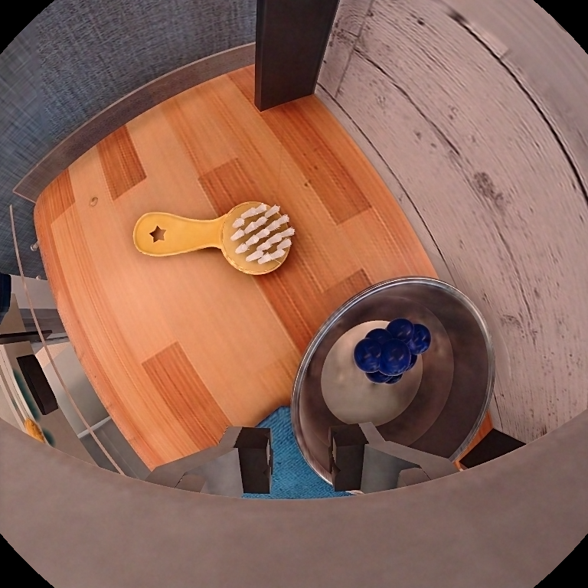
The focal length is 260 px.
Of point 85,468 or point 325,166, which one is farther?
point 325,166

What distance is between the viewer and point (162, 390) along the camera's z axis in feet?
0.460

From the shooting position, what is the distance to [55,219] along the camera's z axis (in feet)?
0.444

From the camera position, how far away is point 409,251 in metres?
0.161

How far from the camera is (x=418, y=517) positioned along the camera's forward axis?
0.94 inches

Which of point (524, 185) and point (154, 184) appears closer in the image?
point (524, 185)

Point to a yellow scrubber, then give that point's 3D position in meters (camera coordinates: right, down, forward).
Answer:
(256,232), at (-0.020, -0.033, 0.136)

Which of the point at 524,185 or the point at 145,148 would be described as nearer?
the point at 524,185

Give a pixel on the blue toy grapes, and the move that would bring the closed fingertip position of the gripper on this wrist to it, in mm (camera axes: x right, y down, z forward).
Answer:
(370,352), offset (36, -23, 42)

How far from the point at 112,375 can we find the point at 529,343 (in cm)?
25.5

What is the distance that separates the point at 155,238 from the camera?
144 mm

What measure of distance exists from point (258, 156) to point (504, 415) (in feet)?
0.875

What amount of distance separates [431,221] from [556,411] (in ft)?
0.485

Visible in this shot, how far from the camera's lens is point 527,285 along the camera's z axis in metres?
0.092

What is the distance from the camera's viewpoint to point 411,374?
0.513 feet

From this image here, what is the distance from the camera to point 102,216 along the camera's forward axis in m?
0.140

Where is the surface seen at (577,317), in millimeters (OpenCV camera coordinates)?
(127, 10, 66)

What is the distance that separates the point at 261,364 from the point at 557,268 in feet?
0.530

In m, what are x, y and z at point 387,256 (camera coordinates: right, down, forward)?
(0.060, -0.024, 0.159)
